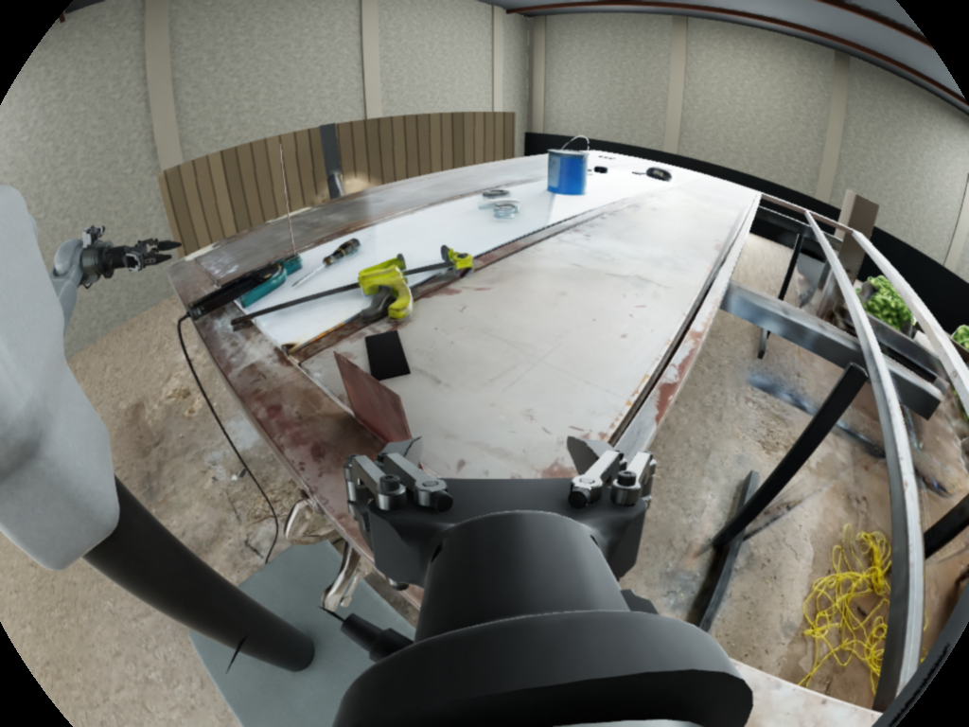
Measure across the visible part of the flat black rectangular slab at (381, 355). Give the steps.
Real span: about 5.2 cm
Edges: (368, 359), (403, 351)
Span in the image = sqrt((403 - 368)^2 + (359 - 351)^2) = 36 px
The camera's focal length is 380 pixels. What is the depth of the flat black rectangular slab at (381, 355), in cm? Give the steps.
Depth = focal length * real span / span in the image = 380 * 5.2 / 36 = 54.9 cm
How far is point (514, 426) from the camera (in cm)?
41.7
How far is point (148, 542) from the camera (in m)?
0.32
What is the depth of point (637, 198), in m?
1.40
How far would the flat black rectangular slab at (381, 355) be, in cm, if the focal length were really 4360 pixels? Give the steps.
Depth = focal length * real span / span in the image = 4360 * 5.2 / 36 = 629.8 cm
